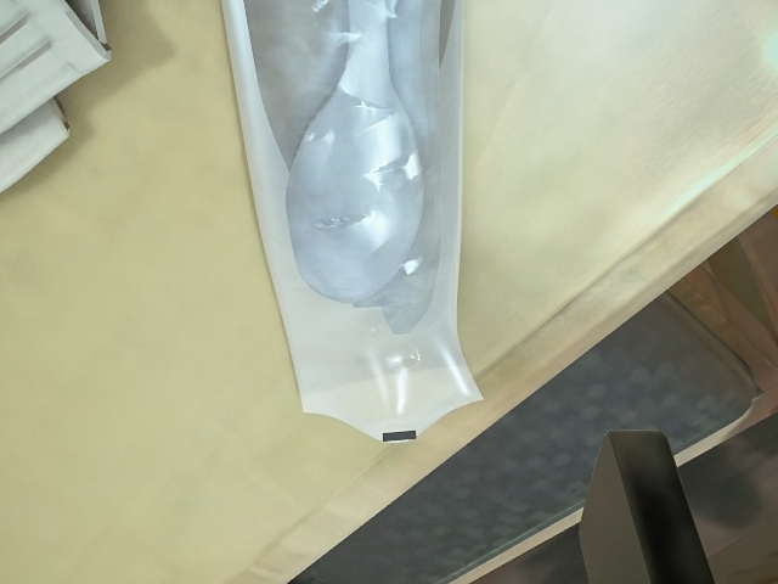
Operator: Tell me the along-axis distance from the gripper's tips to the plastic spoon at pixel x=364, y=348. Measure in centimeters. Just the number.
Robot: 9
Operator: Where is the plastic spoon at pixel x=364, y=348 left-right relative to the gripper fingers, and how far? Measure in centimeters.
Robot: right by 2
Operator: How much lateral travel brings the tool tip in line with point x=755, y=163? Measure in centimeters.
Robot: right by 12
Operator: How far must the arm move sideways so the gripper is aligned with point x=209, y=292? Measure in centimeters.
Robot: left by 2
